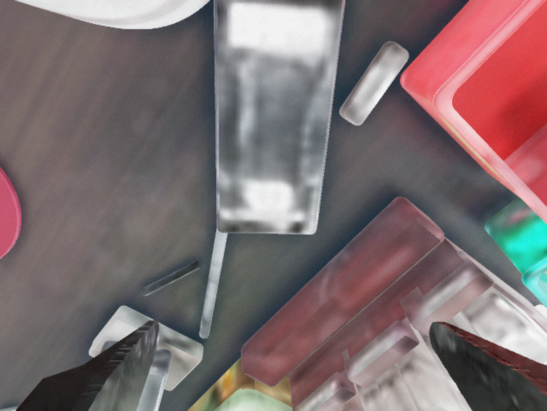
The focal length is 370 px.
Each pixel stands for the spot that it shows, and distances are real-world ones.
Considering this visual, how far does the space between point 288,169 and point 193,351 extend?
0.142 meters

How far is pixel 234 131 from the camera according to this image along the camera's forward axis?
0.169 metres

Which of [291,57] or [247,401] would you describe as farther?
[247,401]

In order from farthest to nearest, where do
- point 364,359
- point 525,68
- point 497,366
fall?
point 364,359, point 525,68, point 497,366

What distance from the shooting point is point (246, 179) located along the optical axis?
0.592ft

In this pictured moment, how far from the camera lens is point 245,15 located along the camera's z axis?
14.9 centimetres

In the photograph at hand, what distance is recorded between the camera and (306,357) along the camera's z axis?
23.2 centimetres

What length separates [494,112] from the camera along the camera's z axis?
19.2 centimetres

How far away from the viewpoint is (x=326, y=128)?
0.172 m

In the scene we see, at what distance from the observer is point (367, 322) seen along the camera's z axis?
0.755ft

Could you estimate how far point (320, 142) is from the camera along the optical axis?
17.5 cm

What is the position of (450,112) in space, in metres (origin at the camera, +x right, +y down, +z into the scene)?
(0.064, -0.034, 0.137)

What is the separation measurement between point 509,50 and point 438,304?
0.129 metres

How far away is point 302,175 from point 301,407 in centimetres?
15.5

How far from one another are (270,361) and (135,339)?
6.48 inches

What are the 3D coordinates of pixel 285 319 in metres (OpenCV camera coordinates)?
(0.007, 0.070, 0.226)

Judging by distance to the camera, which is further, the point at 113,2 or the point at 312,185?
the point at 312,185
